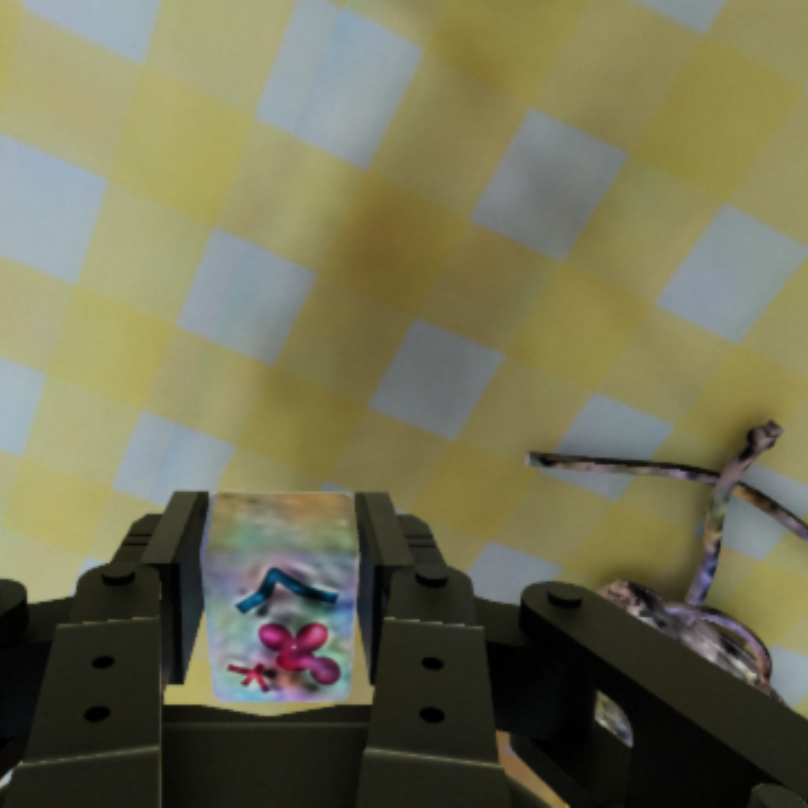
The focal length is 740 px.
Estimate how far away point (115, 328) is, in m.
0.190
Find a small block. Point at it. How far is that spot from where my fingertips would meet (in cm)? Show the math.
Where the fingertips would meet: pixel (280, 547), depth ~ 15.1 cm
Small block: pixel (261, 625), depth ~ 14.8 cm
Ahead = object depth - fingertip depth = 14.8 - 15.1 = -0.3 cm
Right of the fingertips ~ -0.4 cm
Down from the fingertips ~ 1.5 cm
Straight-line distance = sqrt(ahead**2 + right**2 + down**2) = sqrt((-0.3)**2 + (-0.4)**2 + 1.5**2) = 1.6 cm
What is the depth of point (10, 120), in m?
0.166
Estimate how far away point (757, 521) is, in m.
0.219
